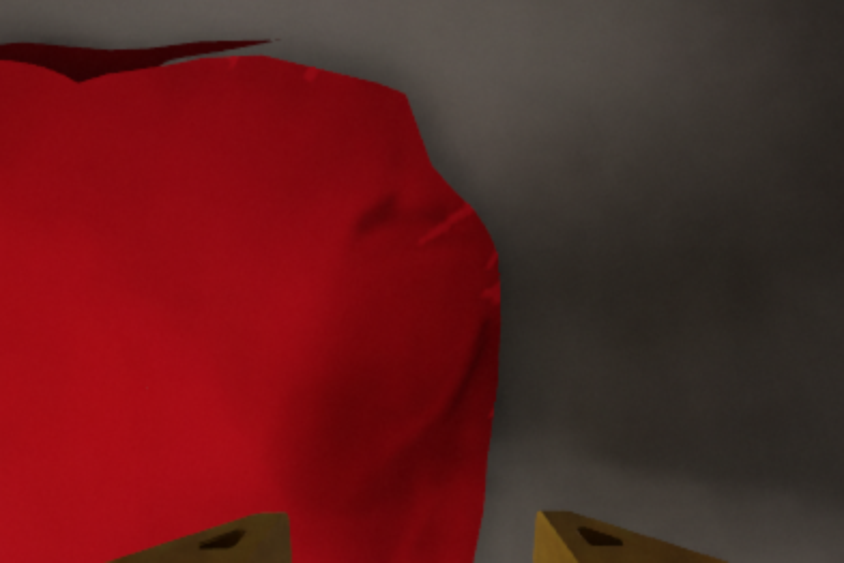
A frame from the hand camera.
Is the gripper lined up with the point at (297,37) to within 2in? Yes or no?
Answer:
No.
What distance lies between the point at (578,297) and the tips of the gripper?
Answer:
About 5.4cm.
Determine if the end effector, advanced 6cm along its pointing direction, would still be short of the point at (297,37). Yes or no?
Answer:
No.
